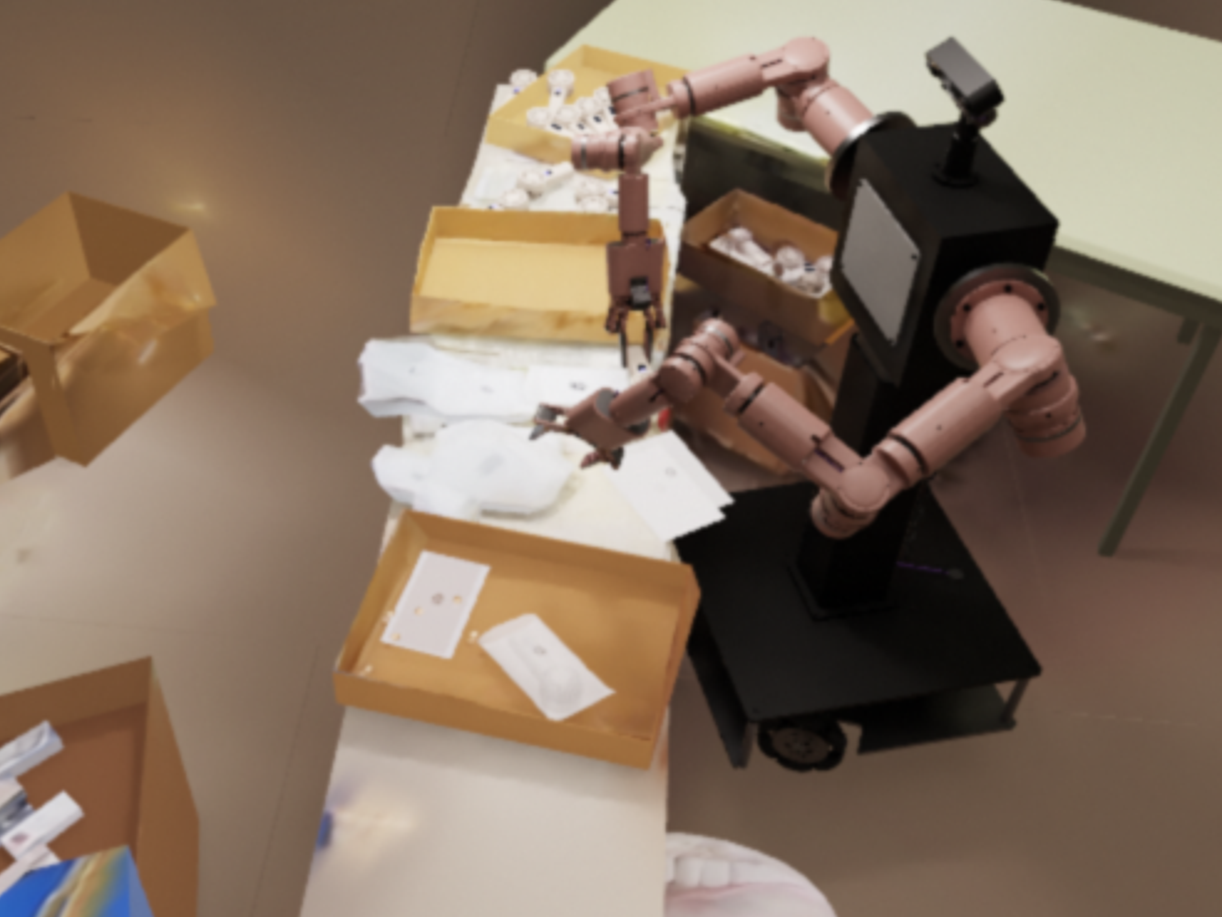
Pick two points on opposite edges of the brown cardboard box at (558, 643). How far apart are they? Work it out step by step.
True span ≈ 45.4 cm
Endpoints: (362, 601), (677, 669)
Apparent span = sqrt((677 - 362)^2 + (669 - 601)^2) = 322 px
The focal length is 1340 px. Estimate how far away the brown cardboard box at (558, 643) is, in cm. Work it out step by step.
Distance = focal length * true span / apparent span = 1340 * 45.4 / 322 = 188.9 cm
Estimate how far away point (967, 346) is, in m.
1.911
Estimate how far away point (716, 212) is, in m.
3.047
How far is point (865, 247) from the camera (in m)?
2.107
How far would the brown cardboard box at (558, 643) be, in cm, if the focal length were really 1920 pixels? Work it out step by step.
Distance = focal length * true span / apparent span = 1920 * 45.4 / 322 = 270.7 cm
